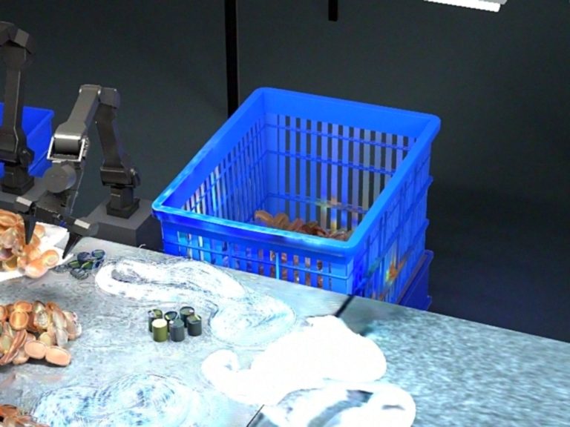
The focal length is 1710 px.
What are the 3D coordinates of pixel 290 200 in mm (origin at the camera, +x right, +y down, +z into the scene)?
(15, -35, 4665)

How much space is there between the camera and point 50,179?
364.4cm

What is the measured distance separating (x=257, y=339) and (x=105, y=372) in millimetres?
339

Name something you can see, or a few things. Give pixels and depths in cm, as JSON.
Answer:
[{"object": "large blue crate", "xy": [387, 240], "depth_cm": 420.2}]

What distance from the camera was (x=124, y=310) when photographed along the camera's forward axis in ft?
12.652

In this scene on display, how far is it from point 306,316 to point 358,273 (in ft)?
0.781

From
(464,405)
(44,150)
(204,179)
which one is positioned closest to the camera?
(464,405)

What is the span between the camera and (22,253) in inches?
156.61

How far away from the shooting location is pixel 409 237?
4415 millimetres

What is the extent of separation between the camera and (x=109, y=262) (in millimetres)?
4010

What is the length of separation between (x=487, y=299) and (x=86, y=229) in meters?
1.832

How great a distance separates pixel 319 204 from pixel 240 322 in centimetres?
88.9

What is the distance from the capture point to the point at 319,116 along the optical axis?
450.9cm

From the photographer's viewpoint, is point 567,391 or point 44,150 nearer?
point 567,391

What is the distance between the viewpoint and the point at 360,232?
12.843 feet

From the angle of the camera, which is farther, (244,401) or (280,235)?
(280,235)

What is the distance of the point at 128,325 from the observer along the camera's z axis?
12.493 ft

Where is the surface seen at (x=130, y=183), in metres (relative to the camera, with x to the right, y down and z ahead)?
(-0.375, -0.073, 4.151)
